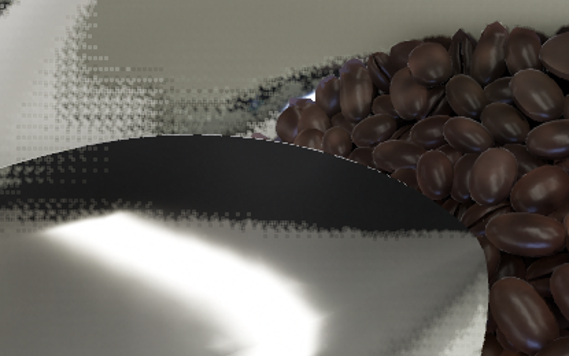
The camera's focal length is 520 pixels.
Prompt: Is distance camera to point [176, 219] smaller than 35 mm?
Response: No.

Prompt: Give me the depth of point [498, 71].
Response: Maybe 99 mm.

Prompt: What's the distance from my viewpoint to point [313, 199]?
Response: Roughly 79 mm.

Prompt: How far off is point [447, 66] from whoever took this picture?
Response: Maybe 104 mm.

